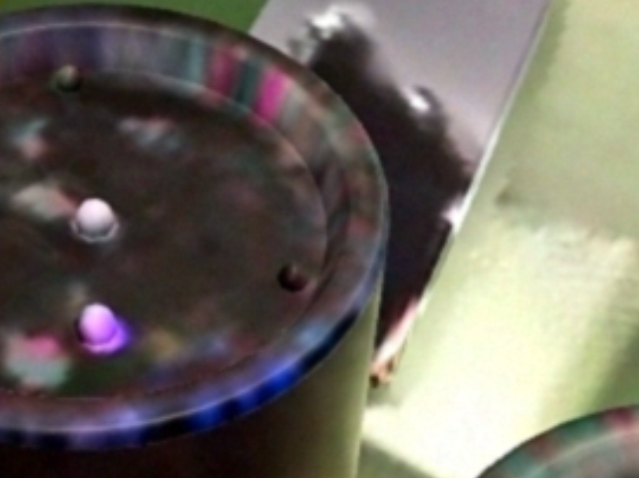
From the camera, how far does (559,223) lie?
1.169ft

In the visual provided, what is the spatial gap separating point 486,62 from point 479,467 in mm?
96

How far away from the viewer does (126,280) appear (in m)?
0.21

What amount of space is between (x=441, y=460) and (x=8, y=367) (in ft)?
0.41

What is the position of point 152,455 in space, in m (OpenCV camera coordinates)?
(-0.018, 0.024, 0.198)

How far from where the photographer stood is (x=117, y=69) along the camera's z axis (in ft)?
0.79

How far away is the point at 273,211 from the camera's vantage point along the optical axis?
0.23 metres

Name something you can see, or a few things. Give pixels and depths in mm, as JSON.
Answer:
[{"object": "cylinder", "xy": [152, 379], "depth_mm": 206}]

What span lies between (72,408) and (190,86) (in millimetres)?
60

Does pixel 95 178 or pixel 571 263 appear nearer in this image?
pixel 95 178

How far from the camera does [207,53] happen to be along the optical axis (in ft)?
0.78

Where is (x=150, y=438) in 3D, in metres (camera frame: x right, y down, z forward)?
(-0.018, 0.022, 0.195)

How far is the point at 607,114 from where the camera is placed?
0.38 meters

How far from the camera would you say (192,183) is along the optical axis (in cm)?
22.7

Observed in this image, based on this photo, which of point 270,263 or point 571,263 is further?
point 571,263

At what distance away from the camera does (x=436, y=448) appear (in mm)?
317
